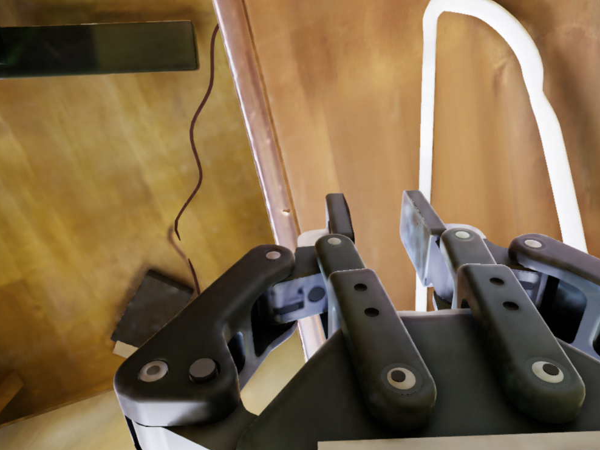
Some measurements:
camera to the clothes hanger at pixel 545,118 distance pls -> about 23.3 centimetres
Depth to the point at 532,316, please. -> about 8.4 centimetres
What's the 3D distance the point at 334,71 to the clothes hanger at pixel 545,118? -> about 12.2 centimetres
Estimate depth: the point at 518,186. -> about 26.0 centimetres
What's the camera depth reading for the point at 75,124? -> about 71.5 centimetres
